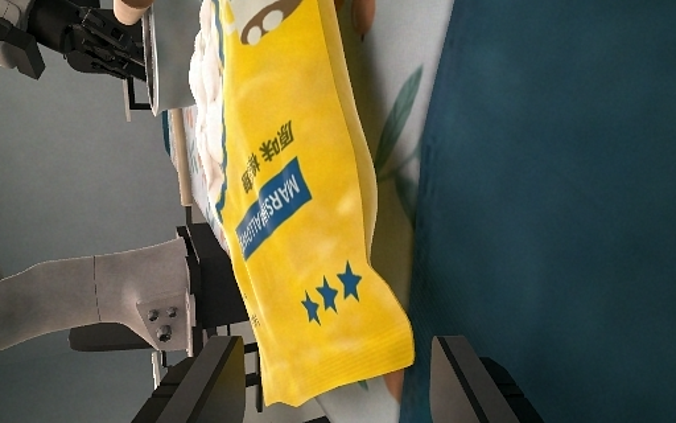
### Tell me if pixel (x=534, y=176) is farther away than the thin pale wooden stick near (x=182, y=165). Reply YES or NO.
NO.

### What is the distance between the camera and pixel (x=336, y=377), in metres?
0.159m, roughly.

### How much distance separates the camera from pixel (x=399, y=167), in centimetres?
I'd estimate 16.4cm.

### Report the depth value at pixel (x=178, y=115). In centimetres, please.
68.9cm from the camera.

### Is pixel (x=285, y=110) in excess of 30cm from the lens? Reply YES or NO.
NO.

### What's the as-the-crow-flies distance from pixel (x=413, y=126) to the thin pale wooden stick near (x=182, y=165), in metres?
Looks like 0.590m.

